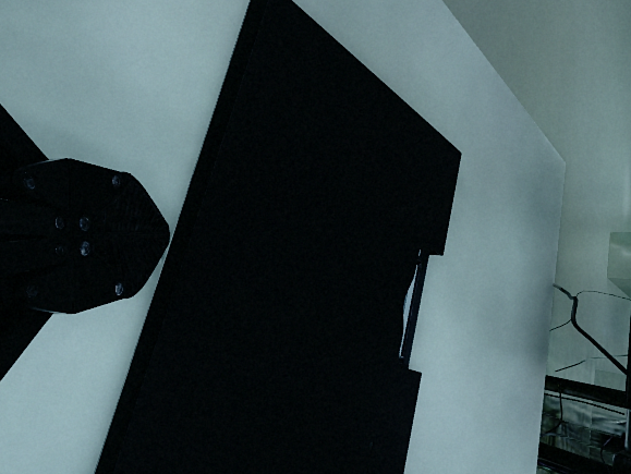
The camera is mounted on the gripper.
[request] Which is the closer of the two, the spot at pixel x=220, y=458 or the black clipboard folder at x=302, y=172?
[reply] The spot at pixel x=220, y=458.
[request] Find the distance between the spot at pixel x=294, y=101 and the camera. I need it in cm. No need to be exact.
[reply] 26 cm.
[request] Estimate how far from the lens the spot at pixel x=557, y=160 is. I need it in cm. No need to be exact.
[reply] 65 cm.
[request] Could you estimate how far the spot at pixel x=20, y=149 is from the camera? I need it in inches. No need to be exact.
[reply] 4 in.
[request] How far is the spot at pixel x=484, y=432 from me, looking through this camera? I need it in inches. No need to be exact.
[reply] 19 in.
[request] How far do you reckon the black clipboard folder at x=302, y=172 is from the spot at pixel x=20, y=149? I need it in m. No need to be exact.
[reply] 0.17 m.
